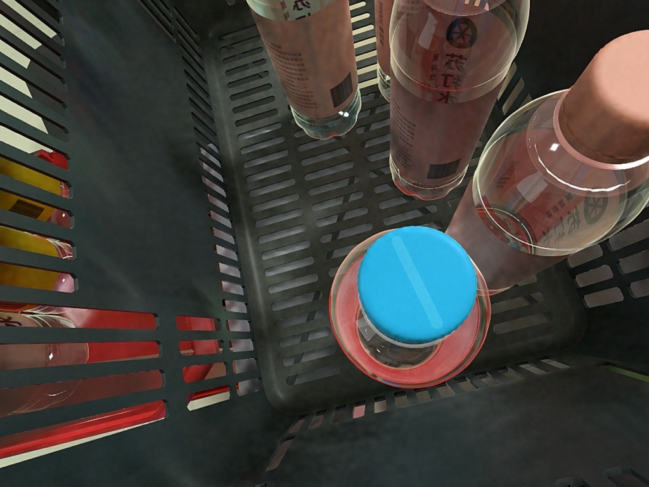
Seen from the camera, pixel x=268, y=104 lies at a depth of 36.7 centimetres.
The shopping basket at x=539, y=425 lies at roughly 16.1 centimetres from the camera.
The depth of pixel x=265, y=345 is 30.8 centimetres.
The depth of pixel x=586, y=250 is 37.0 centimetres.
Seen from the camera, pixel x=336, y=426 lies at a depth of 23.1 centimetres.
A straight line from the shopping basket at x=539, y=425 to pixel x=517, y=103 would be 22.6 centimetres long.
From the lens, pixel x=517, y=103 is about 29.0 centimetres away.
